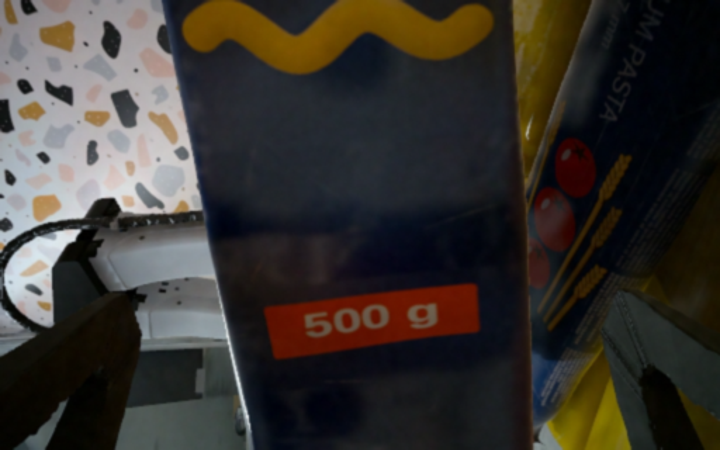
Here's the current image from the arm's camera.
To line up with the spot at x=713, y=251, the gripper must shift right.
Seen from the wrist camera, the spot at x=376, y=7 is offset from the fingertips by 0.1 cm right.
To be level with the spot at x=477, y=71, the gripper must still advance 2.8 cm.
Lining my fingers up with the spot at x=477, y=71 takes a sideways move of 2.1 cm right.
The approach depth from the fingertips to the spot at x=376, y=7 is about 3.2 cm.
